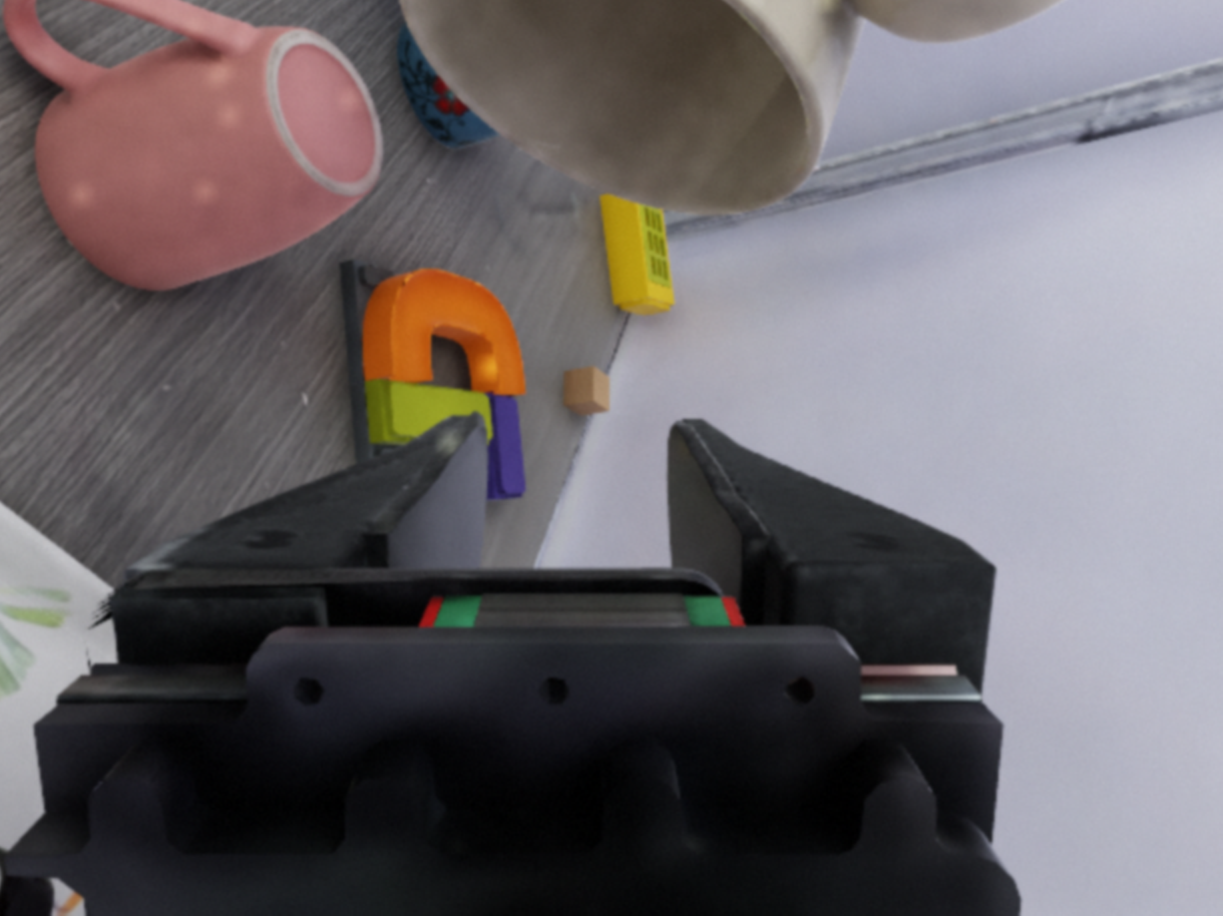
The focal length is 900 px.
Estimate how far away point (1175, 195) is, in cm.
67.0
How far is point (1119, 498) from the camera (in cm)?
49.9
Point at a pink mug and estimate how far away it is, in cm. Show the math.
Location: (189, 201)
Edges: (36, 143), (358, 73)
Size in the image = √((358 − 36)² + (143 − 73)²) = 330 px
Real size ≈ 11.7 cm
Depth = focal length × real size / size in the image = 900 × 11.7 / 330 = 31.9 cm
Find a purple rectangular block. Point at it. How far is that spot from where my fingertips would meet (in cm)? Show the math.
Where the fingertips would meet: pixel (574, 491), depth ≈ 16.8 cm
Purple rectangular block: pixel (500, 486), depth ≈ 53.1 cm
Ahead = object depth − fingertip depth = 53.1 − 16.8 = 36.3 cm
Right of the fingertips ≈ -5.0 cm
Down from the fingertips ≈ 2.0 cm
Distance = √(ahead² + right² + down²) = √(36.3² + (-5.0)² + 2.0²) = 36.7 cm
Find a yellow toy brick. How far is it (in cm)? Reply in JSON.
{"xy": [648, 277], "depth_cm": 76.7}
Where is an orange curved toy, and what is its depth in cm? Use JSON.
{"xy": [456, 311], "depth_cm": 52.2}
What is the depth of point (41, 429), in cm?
31.2
